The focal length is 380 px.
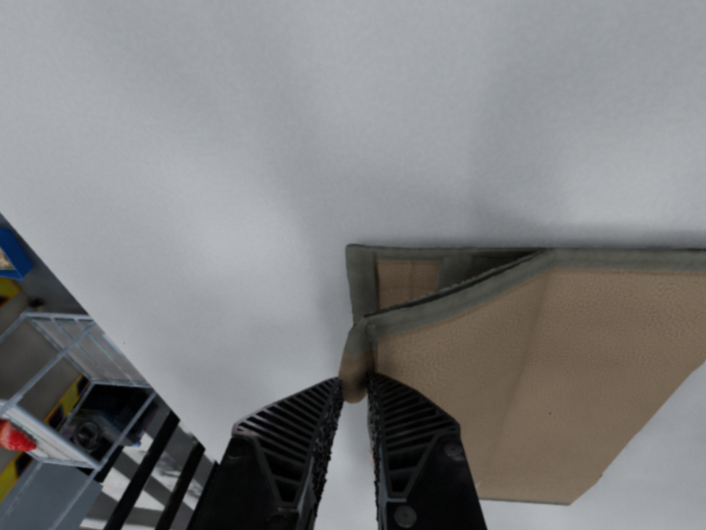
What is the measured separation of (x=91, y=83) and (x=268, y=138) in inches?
3.13

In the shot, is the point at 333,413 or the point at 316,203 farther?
the point at 316,203

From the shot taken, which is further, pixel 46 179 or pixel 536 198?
pixel 46 179

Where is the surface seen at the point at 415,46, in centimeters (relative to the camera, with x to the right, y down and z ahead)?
(2.4, -8.2, 14.2)

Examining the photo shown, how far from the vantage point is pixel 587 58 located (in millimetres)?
134

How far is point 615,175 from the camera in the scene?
160 mm

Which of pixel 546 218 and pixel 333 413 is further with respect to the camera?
pixel 546 218

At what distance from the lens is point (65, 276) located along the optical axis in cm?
27.3

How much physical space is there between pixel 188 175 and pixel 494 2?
15.6 centimetres

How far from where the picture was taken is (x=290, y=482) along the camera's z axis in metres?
0.102

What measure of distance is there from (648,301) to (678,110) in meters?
0.095

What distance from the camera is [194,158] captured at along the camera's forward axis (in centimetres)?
19.2

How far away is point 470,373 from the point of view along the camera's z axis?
19.8 centimetres

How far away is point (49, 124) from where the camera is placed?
193 millimetres

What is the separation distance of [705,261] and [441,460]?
0.163 metres

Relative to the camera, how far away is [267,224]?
212 millimetres

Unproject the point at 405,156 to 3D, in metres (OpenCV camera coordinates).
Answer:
(0.024, -0.049, 0.172)
